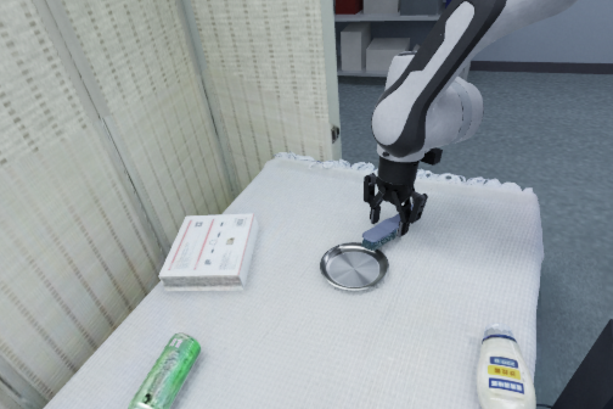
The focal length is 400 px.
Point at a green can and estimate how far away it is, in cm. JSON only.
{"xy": [163, 395], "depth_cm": 60.7}
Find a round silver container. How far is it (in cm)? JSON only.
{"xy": [347, 267], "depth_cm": 83.5}
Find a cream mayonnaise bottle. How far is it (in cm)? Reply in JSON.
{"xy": [499, 381], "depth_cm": 57.3}
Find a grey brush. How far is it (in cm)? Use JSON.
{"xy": [376, 234], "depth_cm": 84.3}
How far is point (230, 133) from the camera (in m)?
1.378
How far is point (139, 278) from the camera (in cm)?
103.8
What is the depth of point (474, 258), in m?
0.821
